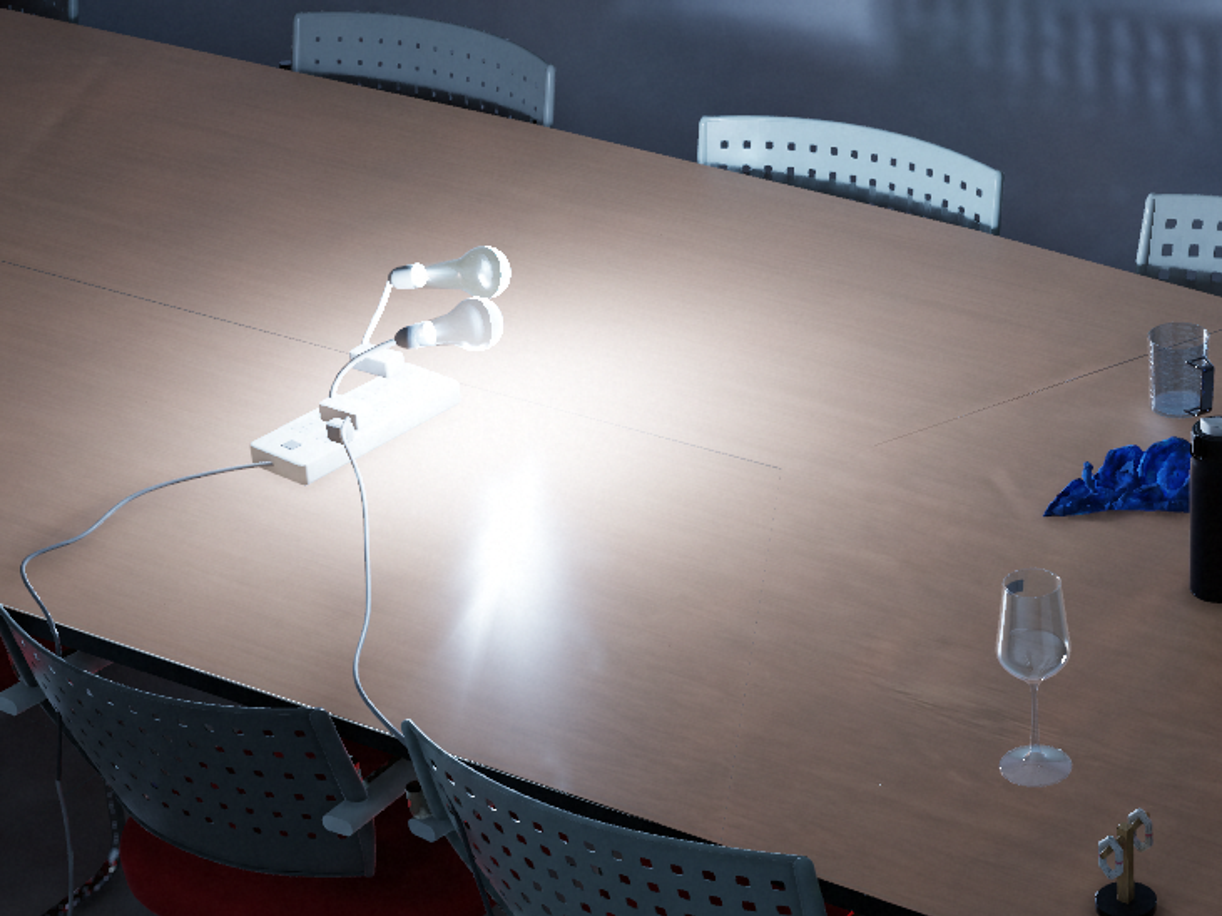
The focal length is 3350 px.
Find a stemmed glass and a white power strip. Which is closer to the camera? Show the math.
Stemmed glass: pixel (1032, 590), depth ~ 340.7 cm
White power strip: pixel (402, 407), depth ~ 418.0 cm
Depths: 340.7 < 418.0
Closer: stemmed glass
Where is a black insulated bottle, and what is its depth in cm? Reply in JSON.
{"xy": [1209, 547], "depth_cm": 371.2}
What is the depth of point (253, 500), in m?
4.049
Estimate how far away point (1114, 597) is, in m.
3.765
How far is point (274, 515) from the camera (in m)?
4.014
